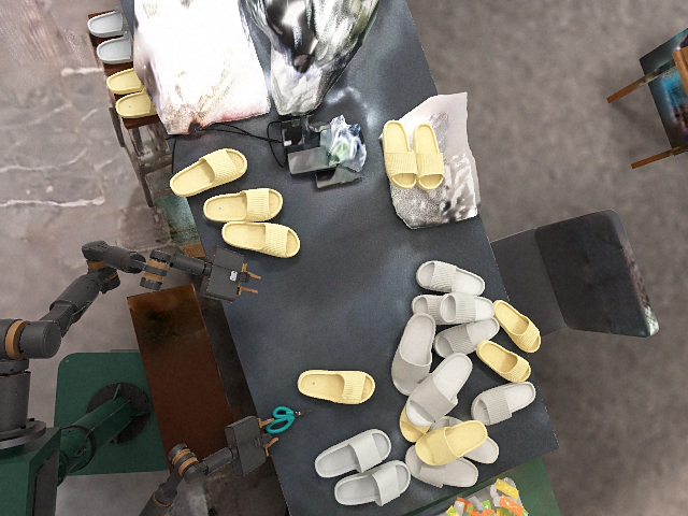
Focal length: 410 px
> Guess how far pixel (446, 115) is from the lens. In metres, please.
1.51
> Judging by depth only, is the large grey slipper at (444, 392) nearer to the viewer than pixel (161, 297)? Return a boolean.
true
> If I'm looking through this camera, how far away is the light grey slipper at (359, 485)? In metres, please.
1.35
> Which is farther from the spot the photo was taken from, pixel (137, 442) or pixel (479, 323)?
pixel (137, 442)
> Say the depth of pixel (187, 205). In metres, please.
2.06
